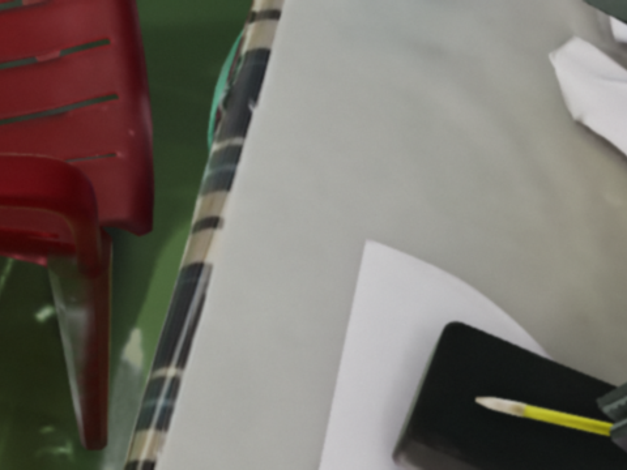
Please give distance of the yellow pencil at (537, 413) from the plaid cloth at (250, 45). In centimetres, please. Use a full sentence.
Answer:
The vector from the yellow pencil at (537, 413) to the plaid cloth at (250, 45) has a length of 29.8 cm.
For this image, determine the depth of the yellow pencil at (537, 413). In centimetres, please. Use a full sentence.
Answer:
The yellow pencil at (537, 413) has a depth from the camera of 92.4 cm.
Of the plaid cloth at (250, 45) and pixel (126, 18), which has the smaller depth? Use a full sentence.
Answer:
Of the plaid cloth at (250, 45) and pixel (126, 18), the shallower in depth is the plaid cloth at (250, 45).
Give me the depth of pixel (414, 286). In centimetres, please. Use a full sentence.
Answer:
Measured from the camera, pixel (414, 286) is 102.7 cm away.
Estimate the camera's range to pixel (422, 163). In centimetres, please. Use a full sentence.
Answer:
As far as I can tell, pixel (422, 163) is 107.1 cm from the camera.
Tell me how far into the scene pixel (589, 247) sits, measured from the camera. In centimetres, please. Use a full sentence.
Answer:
From where the picture was taken, pixel (589, 247) is about 106.4 cm away.
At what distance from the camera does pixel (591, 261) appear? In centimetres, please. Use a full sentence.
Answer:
In camera coordinates, pixel (591, 261) has a depth of 106.0 cm.
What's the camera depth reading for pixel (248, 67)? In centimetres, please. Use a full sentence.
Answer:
In camera coordinates, pixel (248, 67) has a depth of 108.9 cm.
